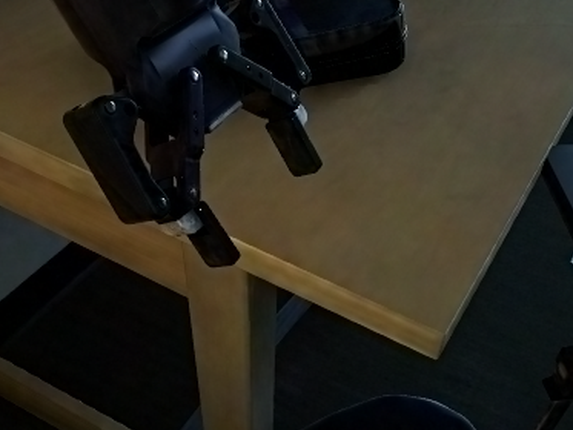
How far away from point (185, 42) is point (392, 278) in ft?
0.693

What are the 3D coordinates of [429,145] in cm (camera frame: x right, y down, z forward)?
(12.3, -5.9, 59.4)

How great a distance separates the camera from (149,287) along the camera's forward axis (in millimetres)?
1491

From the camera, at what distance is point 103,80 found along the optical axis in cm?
64.2

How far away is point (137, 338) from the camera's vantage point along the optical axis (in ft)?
4.564

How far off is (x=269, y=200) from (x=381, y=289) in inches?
4.63

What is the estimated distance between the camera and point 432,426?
977 mm

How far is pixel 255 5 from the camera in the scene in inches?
15.88

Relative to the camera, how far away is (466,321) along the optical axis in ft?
4.741

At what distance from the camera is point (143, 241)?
59.9 centimetres

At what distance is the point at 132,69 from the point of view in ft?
1.123

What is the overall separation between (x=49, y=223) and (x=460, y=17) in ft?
1.552

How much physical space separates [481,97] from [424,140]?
9.6cm

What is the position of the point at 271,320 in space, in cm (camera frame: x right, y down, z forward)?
(-1.3, 9.3, 60.8)

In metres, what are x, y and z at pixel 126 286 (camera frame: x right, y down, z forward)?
(-0.333, 0.154, 1.493)

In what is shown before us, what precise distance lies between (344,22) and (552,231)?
47.28 inches

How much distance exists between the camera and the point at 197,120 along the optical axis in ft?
1.164

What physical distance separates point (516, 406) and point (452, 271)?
0.932m
